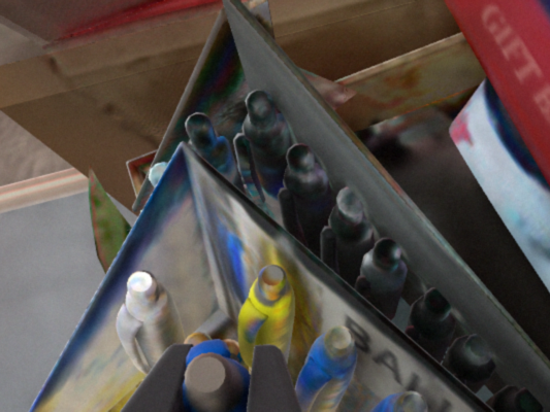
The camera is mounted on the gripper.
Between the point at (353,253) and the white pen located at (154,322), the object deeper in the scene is the point at (353,253).
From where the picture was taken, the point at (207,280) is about 20 centimetres away.
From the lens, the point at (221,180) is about 13 centimetres away.
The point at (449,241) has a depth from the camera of 28 centimetres.
